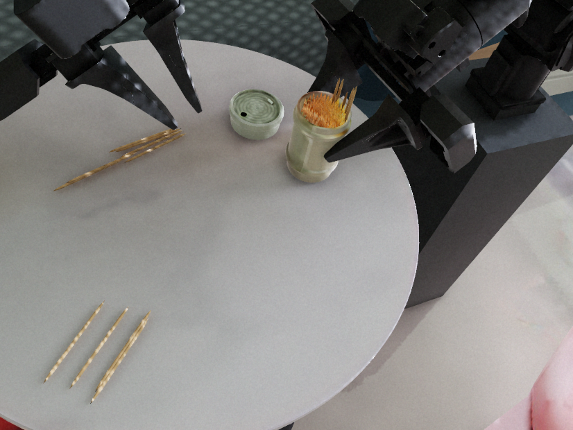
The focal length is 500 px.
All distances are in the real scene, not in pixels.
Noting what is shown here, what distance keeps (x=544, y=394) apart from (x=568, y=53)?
362 mm

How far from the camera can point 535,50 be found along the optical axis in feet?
1.583

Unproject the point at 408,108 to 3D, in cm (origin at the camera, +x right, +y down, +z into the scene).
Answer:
(9.5, -8.3, 38.3)

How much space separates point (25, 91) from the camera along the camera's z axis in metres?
0.320

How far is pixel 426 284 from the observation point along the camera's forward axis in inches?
31.32

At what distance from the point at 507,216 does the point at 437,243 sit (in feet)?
0.365

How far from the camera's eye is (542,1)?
0.437 metres

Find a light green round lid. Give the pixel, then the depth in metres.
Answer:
(256, 104), 0.470 metres

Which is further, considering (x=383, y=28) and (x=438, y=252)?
(x=438, y=252)

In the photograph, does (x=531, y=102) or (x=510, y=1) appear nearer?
(x=510, y=1)

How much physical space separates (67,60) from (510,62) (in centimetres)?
41.2

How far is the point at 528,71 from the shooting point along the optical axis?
49.9 centimetres

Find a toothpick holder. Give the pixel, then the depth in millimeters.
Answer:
[312,139], 402 millimeters

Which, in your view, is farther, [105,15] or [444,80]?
[444,80]

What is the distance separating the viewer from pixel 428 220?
24.94 inches

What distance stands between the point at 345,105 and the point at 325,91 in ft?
0.090

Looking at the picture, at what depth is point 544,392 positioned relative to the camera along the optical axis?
1.810ft

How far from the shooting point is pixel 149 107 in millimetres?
359

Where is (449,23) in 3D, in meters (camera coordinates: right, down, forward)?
(0.108, -0.127, 0.325)
